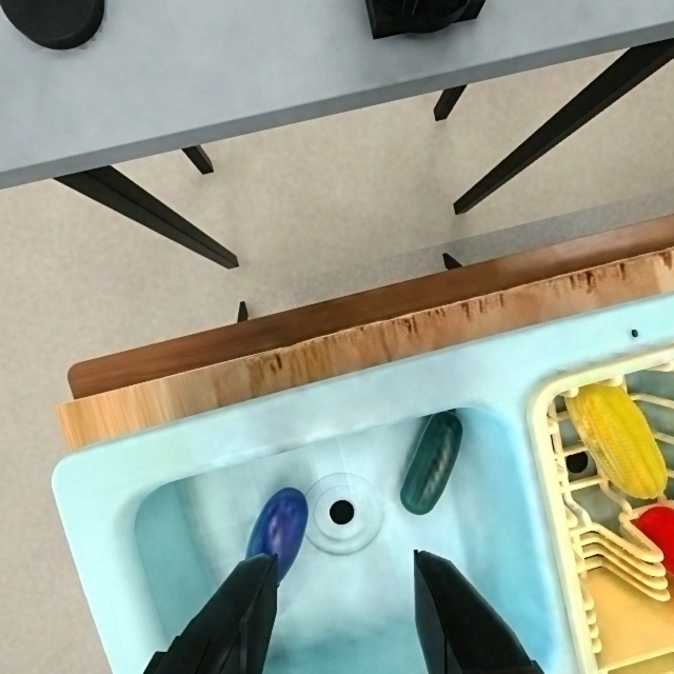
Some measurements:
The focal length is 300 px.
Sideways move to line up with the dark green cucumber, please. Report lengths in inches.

right: 2.3 inches

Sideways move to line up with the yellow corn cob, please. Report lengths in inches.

right: 6.4 inches

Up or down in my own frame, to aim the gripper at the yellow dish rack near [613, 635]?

down

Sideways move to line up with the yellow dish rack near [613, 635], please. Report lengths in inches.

right: 6.1 inches

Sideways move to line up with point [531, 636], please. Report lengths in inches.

right: 4.5 inches

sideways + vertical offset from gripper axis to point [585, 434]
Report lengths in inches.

right: 6.0 inches; up: 1.5 inches

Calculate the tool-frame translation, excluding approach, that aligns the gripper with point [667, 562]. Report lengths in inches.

right: 7.6 inches; down: 1.4 inches

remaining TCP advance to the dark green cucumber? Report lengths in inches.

2.8 inches

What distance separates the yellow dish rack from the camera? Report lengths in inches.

6.7 inches

